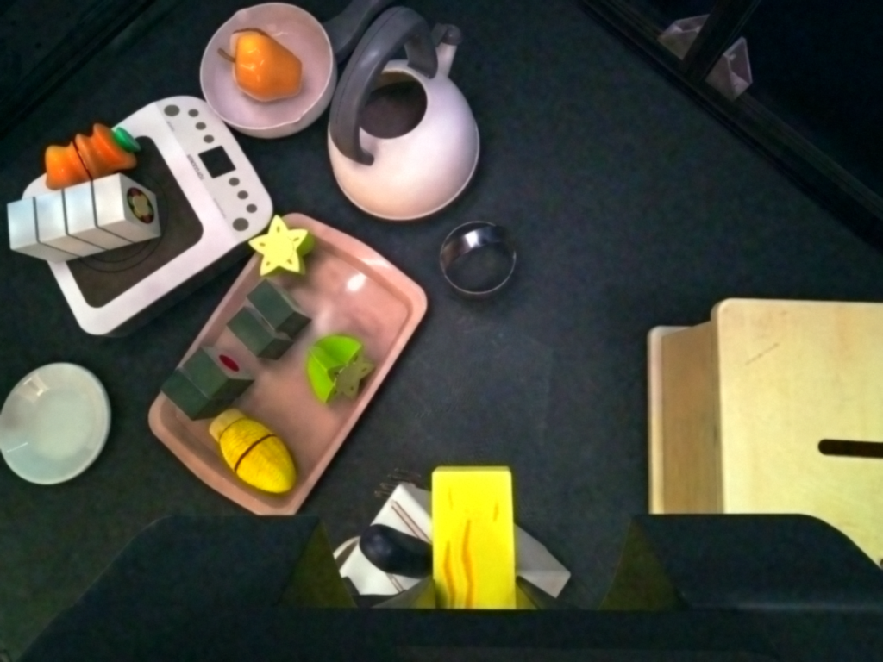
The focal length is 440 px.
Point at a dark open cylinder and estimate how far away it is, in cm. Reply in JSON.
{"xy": [470, 241], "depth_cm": 29.2}
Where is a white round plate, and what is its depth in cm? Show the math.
Location: (63, 415)
Edges: (55, 363), (55, 483)
Size in the image = 483 - 363 = 120 px
Physical size ≈ 9.9 cm
Distance from the camera = focal length × physical size / size in the image = 440 × 9.9 / 120 = 36.3 cm
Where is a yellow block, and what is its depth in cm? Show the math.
Location: (482, 546)
Edges: (432, 538), (513, 537)
Size in the image = √((513 - 432)² + (538 - 537)²) = 81 px
Physical size ≈ 2.5 cm
Distance from the camera = focal length × physical size / size in the image = 440 × 2.5 / 81 = 13.6 cm
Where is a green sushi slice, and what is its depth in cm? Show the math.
Location: (207, 366)
Edges: (196, 350), (240, 395)
Size in the image = √((240 - 196)² + (395 - 350)²) = 63 px
Physical size ≈ 5.0 cm
Distance from the camera = focal length × physical size / size in the image = 440 × 5.0 / 63 = 34.9 cm
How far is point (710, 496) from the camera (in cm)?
25.1
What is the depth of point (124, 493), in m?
0.366
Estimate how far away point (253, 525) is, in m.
0.046
